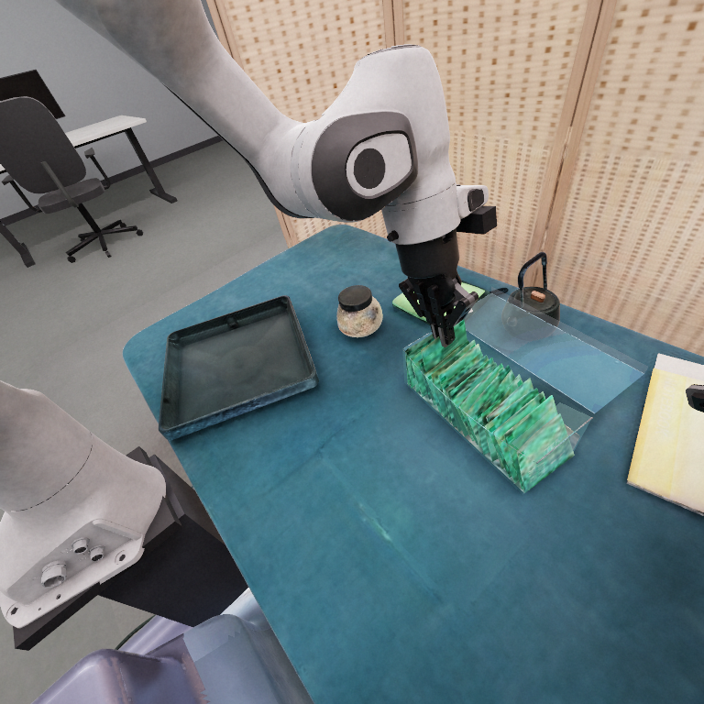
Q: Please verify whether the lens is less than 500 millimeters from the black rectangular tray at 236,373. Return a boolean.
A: False
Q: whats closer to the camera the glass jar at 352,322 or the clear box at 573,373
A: The clear box.
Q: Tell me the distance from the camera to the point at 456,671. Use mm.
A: 356 millimeters.
